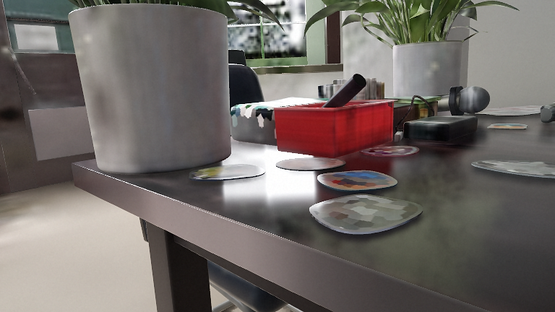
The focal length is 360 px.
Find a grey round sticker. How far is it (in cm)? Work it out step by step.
Pixel: (382, 210)
Edges: (310, 213), (421, 213)
Size in pixels = 421 - 310 = 111 px
Real size ≈ 6.6 cm
Distance = focal length * real size / size in pixels = 360 * 6.6 / 111 = 21.4 cm
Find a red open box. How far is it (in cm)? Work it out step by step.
Pixel: (361, 118)
Edges: (334, 107), (337, 157)
Size in pixels = sqrt((337 - 334)^2 + (157 - 107)^2) = 50 px
Real size ≈ 5.4 cm
Distance = focal length * real size / size in pixels = 360 * 5.4 / 50 = 38.9 cm
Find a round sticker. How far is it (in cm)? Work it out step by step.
Pixel: (320, 162)
Edges: (275, 164), (345, 164)
Size in pixels = 345 - 275 = 70 px
Real size ≈ 6.9 cm
Distance = focal length * real size / size in pixels = 360 * 6.9 / 70 = 35.5 cm
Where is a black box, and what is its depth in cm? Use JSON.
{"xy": [426, 131], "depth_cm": 47.1}
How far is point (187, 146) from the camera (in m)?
0.363
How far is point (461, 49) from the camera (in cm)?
84.4
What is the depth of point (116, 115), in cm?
34.6
